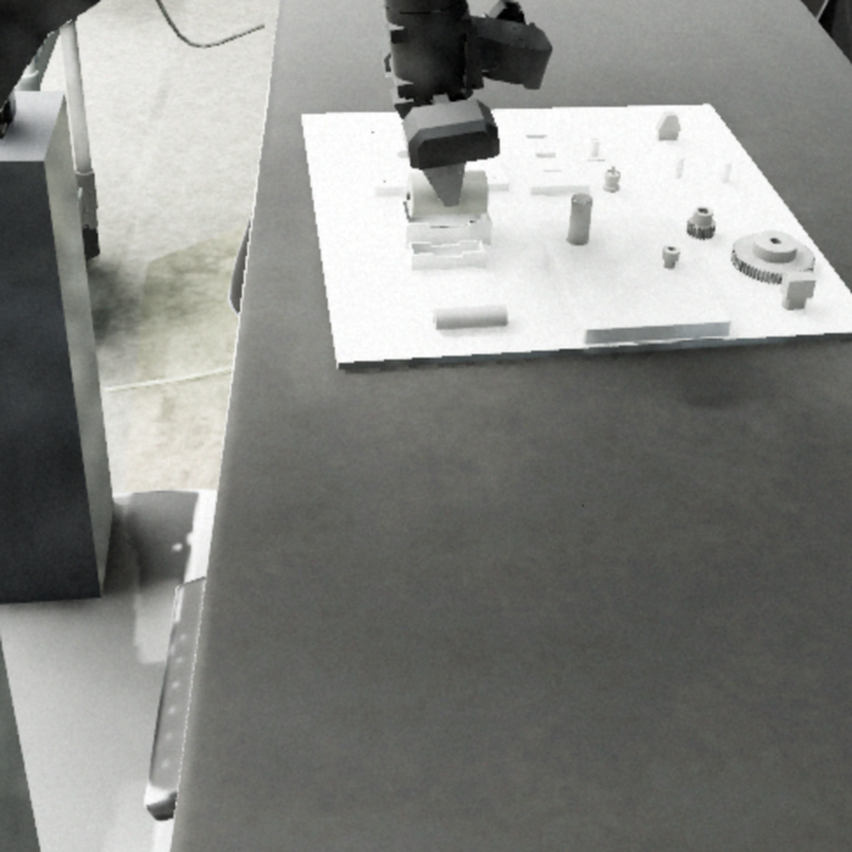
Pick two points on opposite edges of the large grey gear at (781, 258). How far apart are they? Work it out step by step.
Actual size ≈ 6.1 cm
Opposite edges: (732, 249), (813, 265)
Size in the image = √((813 - 732)² + (265 - 249)²) = 83 px
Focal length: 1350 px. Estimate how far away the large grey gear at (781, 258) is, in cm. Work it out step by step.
Distance = focal length · actual size / size in the image = 1350 · 6.1 / 83 = 99.2 cm
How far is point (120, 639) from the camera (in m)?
1.331
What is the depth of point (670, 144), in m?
1.199
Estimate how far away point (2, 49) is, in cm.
69.7
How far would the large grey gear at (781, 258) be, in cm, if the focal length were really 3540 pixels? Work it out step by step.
Distance = focal length · actual size / size in the image = 3540 · 6.1 / 83 = 260.2 cm
